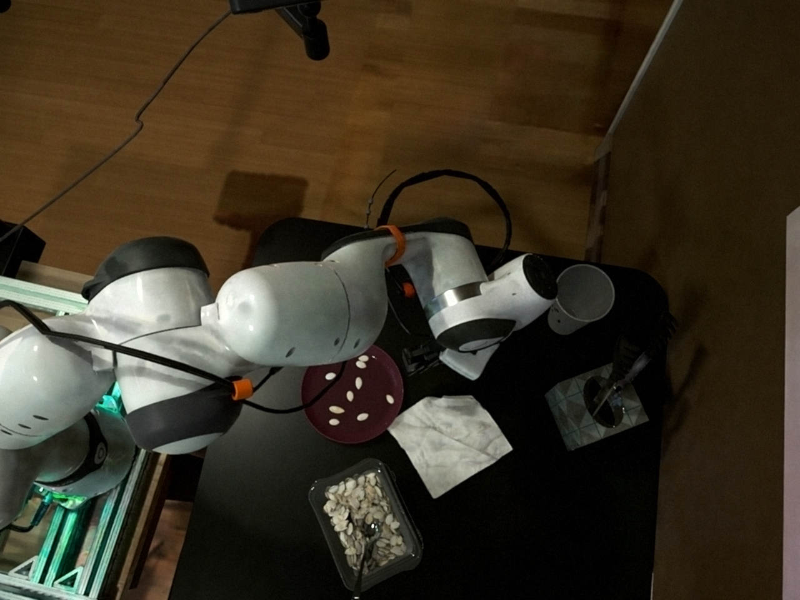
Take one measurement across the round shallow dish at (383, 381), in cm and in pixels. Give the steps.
Actual size ≈ 18.0 cm
Edges: (328, 438), (394, 362)
Size in the image = √((394 - 328)² + (438 - 362)²) = 101 px
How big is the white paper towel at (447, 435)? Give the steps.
Actual size ≈ 15.9 cm
Edges: (423, 398), (473, 474)
Size in the image = √((473 - 423)² + (474 - 398)²) = 91 px
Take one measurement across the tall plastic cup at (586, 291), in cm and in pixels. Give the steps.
Actual size ≈ 12.0 cm
Edges: (550, 310), (610, 279)
Size in the image = √((610 - 550)² + (310 - 279)²) = 68 px
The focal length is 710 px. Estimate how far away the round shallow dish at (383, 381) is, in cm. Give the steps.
Distance from the camera = focal length · actual size / size in the image = 710 · 18.0 / 101 = 126.5 cm
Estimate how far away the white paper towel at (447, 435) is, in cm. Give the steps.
Distance from the camera = focal length · actual size / size in the image = 710 · 15.9 / 91 = 124.1 cm
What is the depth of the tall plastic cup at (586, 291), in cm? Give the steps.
Distance from the camera = focal length · actual size / size in the image = 710 · 12.0 / 68 = 125.3 cm
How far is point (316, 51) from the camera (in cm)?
89.5
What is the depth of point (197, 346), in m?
0.674
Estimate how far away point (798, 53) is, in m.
0.971
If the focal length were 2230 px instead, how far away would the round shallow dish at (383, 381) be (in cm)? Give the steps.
Distance from the camera = focal length · actual size / size in the image = 2230 · 18.0 / 101 = 397.4 cm
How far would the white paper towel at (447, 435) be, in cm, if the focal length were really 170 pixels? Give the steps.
Distance from the camera = focal length · actual size / size in the image = 170 · 15.9 / 91 = 29.7 cm
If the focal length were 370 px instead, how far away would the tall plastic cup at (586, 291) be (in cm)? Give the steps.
Distance from the camera = focal length · actual size / size in the image = 370 · 12.0 / 68 = 65.3 cm
